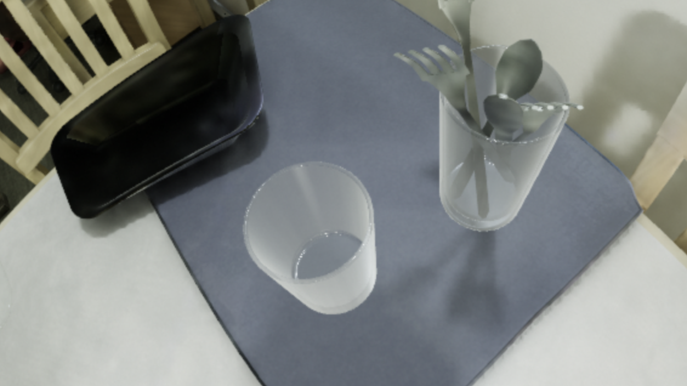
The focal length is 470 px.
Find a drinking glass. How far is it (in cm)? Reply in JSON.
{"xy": [313, 231], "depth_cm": 34.7}
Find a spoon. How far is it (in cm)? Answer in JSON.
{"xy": [514, 83], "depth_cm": 27.9}
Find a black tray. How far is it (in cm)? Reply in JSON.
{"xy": [193, 77], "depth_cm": 41.1}
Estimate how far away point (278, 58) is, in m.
0.438
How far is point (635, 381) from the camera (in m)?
0.317
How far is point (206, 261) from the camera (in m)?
0.362
